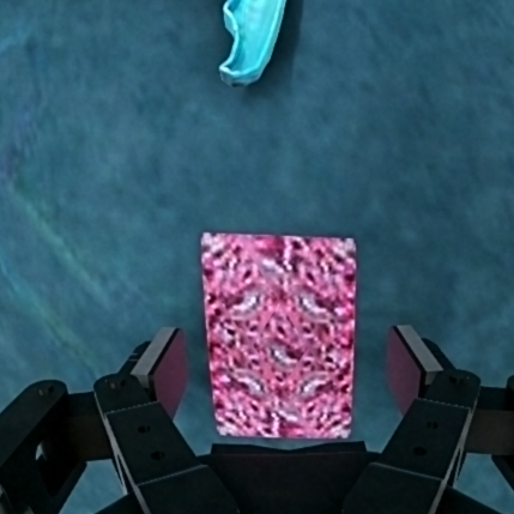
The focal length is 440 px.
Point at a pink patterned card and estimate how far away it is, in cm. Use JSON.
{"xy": [248, 284], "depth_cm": 16.3}
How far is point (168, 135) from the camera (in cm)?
15.1
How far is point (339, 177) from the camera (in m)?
0.159
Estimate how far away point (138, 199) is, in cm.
15.5
